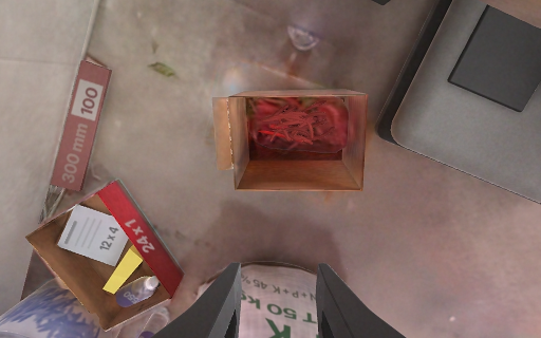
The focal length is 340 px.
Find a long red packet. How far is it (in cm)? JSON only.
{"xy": [86, 114], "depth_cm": 85.1}
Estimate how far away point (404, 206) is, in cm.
88.9
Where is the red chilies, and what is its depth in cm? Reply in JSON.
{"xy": [315, 128], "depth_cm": 76.4}
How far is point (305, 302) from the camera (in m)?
0.734
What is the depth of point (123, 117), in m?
0.864
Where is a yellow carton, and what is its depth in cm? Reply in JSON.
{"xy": [134, 256], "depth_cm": 85.9}
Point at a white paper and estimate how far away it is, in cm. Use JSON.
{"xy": [92, 230], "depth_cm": 91.8}
